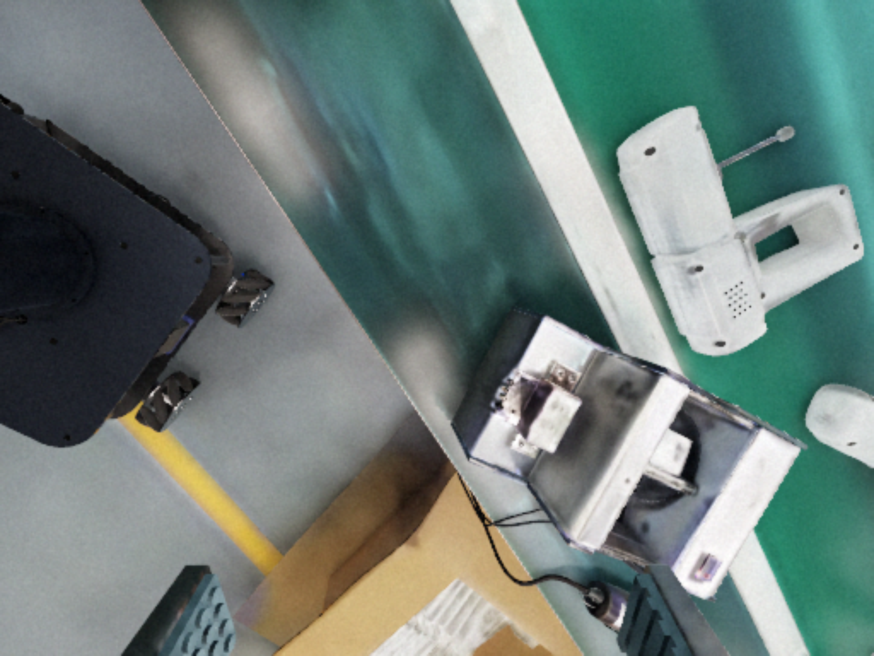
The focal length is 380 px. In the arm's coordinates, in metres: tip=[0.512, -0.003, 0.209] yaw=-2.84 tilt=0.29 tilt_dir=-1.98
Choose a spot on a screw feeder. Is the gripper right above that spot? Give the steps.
Screw feeder: pixel (695, 474)
Where the gripper would land: (381, 342)
Error right in the image: about 0.212 m
Error up in the image: about -0.076 m
Image right, in the arm's axes = (cos(yaw), sin(yaw)) = (cos(-2.84), sin(-2.84)) = (-0.955, -0.297)
Image up, in the arm's axes = (-sin(yaw), cos(yaw)) = (0.297, -0.955)
Move = error right * image right + error up * image up = 0.212 * (-0.955, -0.297) + (-0.076) * (0.297, -0.955) = (-0.225, 0.010) m
Target = tip + move = (0.512, -0.003) + (-0.225, 0.010) = (0.287, 0.007) m
Length of the move = sqrt((-0.225)^2 + 0.010^2) = 0.225 m
Lined up (within 0.02 m)? 0.225 >= 0.02, so no
